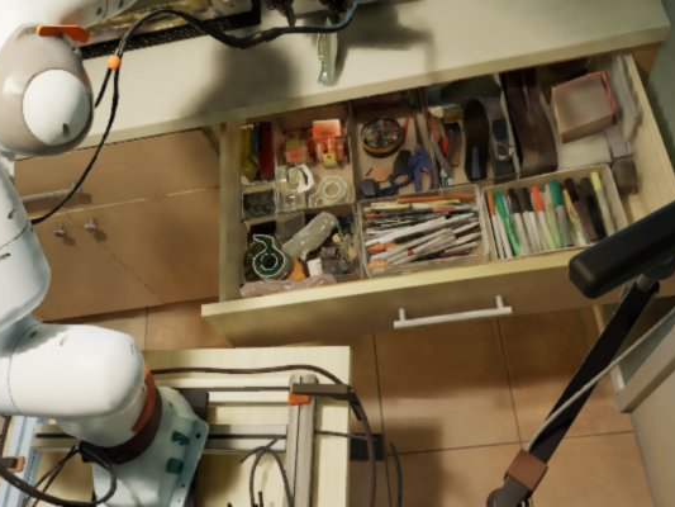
Guess how far the green tape dispenser seen at (326, 47) is from the lens. Use centimeters. A rough figure will do.
=> approximately 112cm
What's the range from the camera to the spot at (593, 179)? Use centimeters. A rough figure will do.
=> approximately 119cm
Find the distance between the spot at (654, 261) and the camera. Use centimeters. A rough figure will do.
=> approximately 51cm
I'm checking: the spot at (356, 327) further than 50cm from the camera? True or false?
=> true
